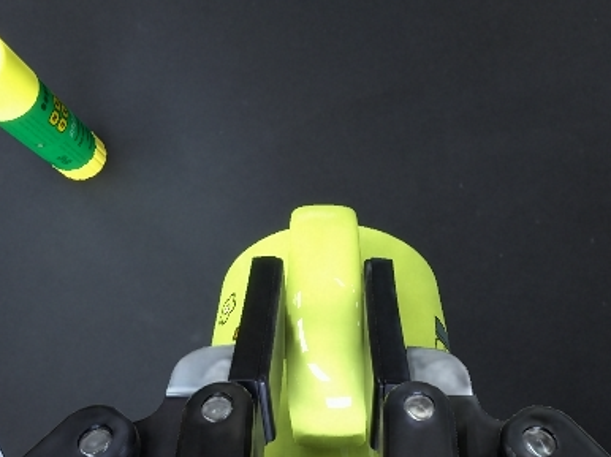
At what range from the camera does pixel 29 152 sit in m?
0.36

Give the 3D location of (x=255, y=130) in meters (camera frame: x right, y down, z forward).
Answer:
(-0.031, -0.062, 0.361)

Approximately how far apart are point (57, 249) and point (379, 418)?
11.39 inches

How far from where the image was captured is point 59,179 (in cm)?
35.9

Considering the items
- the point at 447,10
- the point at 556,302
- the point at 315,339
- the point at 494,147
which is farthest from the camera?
the point at 447,10

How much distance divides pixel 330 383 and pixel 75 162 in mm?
263

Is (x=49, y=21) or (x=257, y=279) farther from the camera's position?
(x=49, y=21)

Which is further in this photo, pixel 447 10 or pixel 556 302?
pixel 447 10

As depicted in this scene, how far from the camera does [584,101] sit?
1.163 feet

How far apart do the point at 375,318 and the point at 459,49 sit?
0.987ft

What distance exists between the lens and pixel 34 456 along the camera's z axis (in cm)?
9.0

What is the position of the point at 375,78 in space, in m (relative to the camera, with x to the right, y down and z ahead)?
(0.046, -0.097, 0.366)

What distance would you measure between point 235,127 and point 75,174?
99mm

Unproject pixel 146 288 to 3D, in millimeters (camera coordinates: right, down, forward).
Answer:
(-93, 35, 339)

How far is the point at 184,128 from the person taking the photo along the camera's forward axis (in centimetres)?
36.3

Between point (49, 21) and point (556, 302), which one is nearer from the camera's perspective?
point (556, 302)

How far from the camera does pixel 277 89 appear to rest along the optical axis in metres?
0.37

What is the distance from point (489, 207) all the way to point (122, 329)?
229 mm

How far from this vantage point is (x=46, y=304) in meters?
0.34

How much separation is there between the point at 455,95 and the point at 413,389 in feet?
0.97

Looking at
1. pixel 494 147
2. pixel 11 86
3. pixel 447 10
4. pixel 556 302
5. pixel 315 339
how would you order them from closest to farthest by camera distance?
1. pixel 315 339
2. pixel 11 86
3. pixel 556 302
4. pixel 494 147
5. pixel 447 10

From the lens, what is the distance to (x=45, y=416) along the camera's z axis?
32.3 cm

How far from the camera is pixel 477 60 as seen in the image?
1.199ft
